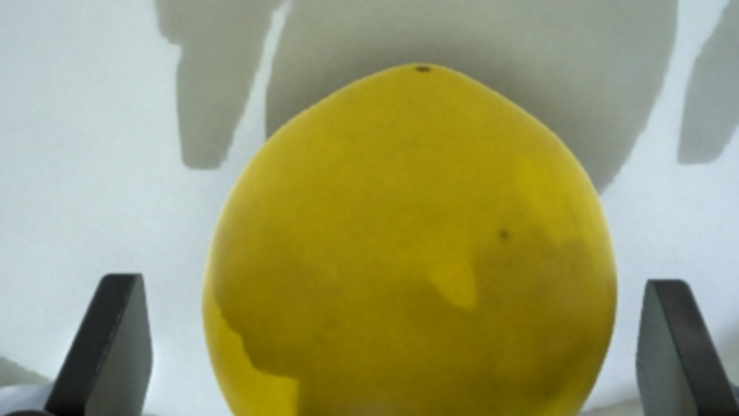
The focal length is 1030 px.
Question: Find which of point column 510, row 48 and point column 438, row 124 lies farther from the camera.
Answer: point column 510, row 48

Question: Is the distance from the camera to point column 231, row 74 smaller than the distance from the camera to the yellow lemon at column 353, row 285? Reply YES or NO.
Answer: NO

Question: How far is point column 102, row 2 from where the picture was taken?
Answer: around 182 millimetres

Question: Out of point column 135, row 346 and point column 527, row 228, which one is the farther away?
Answer: point column 135, row 346

Question: I want to know how far point column 313, row 12 is from the camera.
Answer: around 183 millimetres

